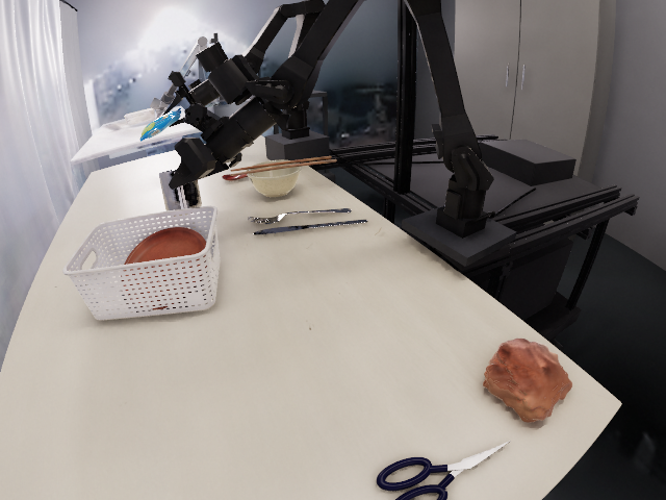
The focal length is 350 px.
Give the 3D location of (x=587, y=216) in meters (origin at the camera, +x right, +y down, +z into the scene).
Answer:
(0.592, -0.079, 0.651)

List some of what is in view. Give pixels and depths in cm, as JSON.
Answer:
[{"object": "blue snack bag", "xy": [154, 130], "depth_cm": 74.4}, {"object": "scissors", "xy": [386, 485], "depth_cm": 23.5}, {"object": "white basket", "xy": [201, 299], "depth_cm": 42.5}, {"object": "silver metal cutlery", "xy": [272, 229], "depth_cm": 61.7}]

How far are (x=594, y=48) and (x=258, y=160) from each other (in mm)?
1646

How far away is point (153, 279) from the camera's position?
1.286 ft

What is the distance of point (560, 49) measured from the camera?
1.279m

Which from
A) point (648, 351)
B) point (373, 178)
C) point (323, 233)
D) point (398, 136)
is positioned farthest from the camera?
point (648, 351)

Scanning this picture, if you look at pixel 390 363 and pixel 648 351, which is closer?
pixel 390 363

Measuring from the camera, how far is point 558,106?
1426mm

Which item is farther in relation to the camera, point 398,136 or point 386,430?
point 398,136

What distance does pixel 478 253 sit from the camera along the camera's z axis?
18.66 inches

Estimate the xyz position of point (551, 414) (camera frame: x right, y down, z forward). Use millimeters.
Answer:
(216, 162, 268)

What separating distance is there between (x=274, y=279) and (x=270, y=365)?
6.27 inches

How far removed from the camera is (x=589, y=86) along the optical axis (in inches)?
48.73

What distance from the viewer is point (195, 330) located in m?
0.405

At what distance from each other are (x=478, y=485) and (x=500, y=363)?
0.131 metres

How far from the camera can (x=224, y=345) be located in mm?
385

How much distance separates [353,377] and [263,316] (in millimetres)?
147

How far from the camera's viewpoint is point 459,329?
0.398 meters
